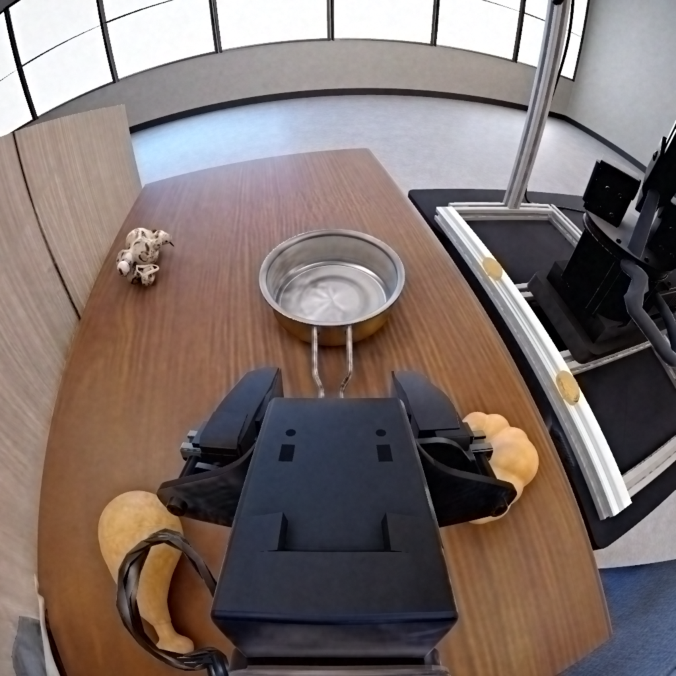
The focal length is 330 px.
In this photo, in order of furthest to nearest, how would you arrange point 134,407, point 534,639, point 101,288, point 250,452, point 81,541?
point 101,288 → point 134,407 → point 81,541 → point 534,639 → point 250,452

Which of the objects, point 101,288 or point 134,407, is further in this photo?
point 101,288

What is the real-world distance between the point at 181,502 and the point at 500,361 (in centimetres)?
20.8

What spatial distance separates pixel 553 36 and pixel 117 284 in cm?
54.6

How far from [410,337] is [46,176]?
1.092ft

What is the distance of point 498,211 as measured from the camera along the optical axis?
416 mm

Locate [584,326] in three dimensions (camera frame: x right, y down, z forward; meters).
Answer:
(0.226, -0.011, 0.248)

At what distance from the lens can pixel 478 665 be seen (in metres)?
0.099

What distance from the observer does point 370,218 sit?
1.043 feet

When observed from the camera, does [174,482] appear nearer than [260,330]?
Yes

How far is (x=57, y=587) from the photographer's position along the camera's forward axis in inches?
4.36

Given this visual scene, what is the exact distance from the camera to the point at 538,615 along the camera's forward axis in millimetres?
111

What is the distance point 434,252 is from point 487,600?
0.267m

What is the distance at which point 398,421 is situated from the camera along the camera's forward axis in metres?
0.060

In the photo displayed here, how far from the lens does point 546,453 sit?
170 mm

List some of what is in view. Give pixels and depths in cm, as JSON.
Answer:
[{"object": "spotted white toy", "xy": [143, 253], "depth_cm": 24.7}, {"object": "silver metal pot", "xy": [353, 267], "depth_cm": 26.9}]

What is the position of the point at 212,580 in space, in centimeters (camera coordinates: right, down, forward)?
(-2.1, 4.1, 4.3)

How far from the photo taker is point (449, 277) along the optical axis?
26.4cm
